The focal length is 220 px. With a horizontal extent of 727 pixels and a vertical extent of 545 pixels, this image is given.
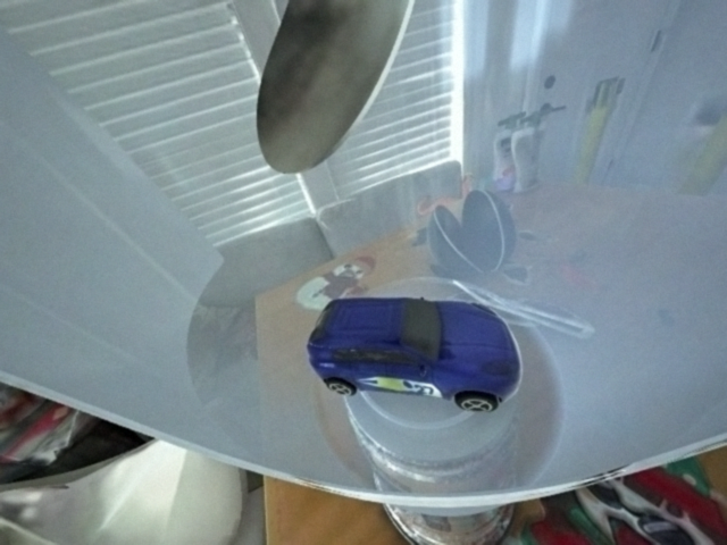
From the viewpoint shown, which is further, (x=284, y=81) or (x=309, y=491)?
(x=309, y=491)

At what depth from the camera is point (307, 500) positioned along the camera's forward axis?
15.5 cm

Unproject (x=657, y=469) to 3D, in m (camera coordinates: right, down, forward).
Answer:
(0.170, 0.114, 0.127)

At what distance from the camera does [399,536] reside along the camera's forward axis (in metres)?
0.132

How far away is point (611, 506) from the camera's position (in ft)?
0.397

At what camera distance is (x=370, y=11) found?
40 millimetres

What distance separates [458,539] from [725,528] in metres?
0.131

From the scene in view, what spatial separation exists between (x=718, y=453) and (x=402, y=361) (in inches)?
8.50

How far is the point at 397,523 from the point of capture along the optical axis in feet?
0.440

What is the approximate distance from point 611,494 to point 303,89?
0.238 m

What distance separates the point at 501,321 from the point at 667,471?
6.75 inches

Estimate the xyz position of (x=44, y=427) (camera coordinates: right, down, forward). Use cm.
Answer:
(-110.1, 53.6, 75.9)

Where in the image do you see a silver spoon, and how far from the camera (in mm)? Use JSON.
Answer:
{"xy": [322, 98], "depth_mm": 45}

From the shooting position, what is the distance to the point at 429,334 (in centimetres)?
6.6

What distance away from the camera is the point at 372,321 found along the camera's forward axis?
0.239 ft

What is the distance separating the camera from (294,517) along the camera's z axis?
150 millimetres

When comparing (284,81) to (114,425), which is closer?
(284,81)

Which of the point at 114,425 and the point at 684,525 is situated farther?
the point at 114,425

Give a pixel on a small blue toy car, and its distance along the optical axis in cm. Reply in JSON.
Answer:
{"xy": [482, 369], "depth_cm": 5.9}
